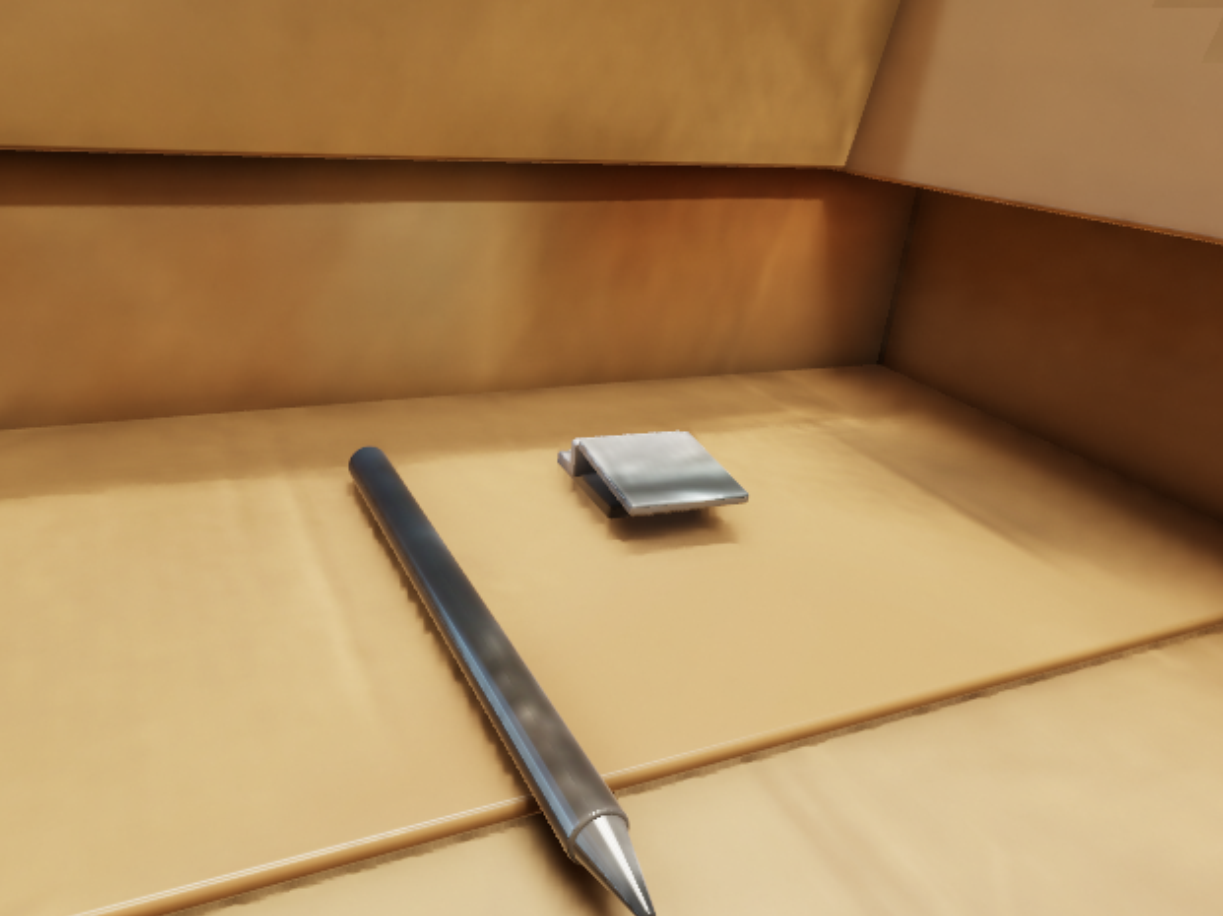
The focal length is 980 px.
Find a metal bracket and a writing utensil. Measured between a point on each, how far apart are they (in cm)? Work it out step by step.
Metal bracket: pixel (625, 477), depth ≈ 23.5 cm
Writing utensil: pixel (477, 643), depth ≈ 17.3 cm
Offset in the image plane ≈ 4.0 cm
Depth offset = 23.5 − 17.3 = 6.2 cm
Distance = √(offset in the image plane² + depth offset²) = √(4.0² + 6.2²) = 7.4 cm
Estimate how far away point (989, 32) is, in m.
0.29
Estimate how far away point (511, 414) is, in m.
0.30
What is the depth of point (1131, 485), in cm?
29.1
